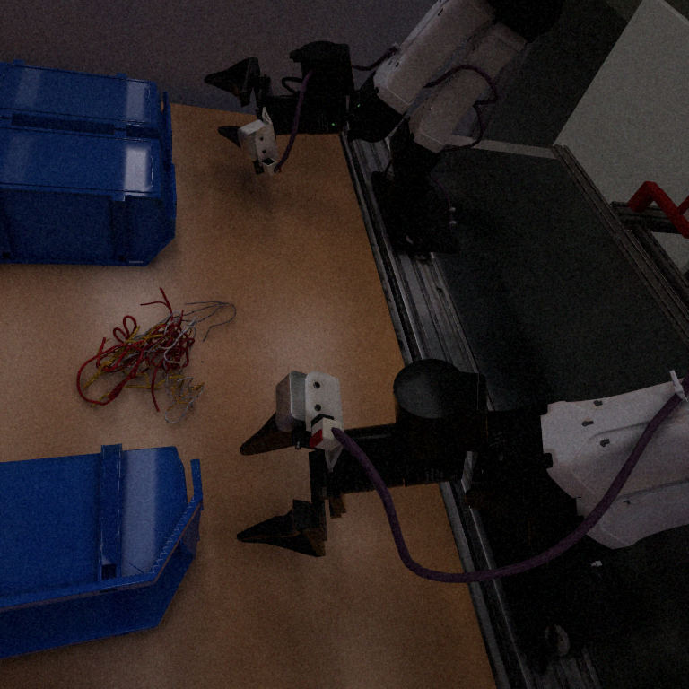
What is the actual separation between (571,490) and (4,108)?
80.5cm

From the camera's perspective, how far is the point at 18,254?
69.1 centimetres

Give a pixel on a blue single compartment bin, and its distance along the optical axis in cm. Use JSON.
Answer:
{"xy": [105, 561], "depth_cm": 37.8}

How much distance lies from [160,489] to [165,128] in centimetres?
64.0

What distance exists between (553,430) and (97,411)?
479 mm

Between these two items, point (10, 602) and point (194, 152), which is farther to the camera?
point (194, 152)

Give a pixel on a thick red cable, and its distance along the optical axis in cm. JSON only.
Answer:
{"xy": [115, 394], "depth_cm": 58.1}

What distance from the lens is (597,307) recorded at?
3.154 ft

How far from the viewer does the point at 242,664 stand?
0.490m

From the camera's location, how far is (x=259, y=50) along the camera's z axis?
3.259 ft

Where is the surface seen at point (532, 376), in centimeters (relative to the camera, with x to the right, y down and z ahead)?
(28.7, 4.9, 81.4)

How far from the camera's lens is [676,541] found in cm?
69.9

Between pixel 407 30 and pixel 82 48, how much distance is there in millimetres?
593

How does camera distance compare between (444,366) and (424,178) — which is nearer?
(444,366)

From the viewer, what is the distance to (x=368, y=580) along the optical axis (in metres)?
0.564

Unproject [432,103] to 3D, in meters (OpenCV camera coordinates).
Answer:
(0.131, -0.358, 0.793)

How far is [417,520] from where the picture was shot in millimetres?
620

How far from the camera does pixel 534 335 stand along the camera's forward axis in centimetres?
87.1

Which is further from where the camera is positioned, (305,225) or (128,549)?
(305,225)
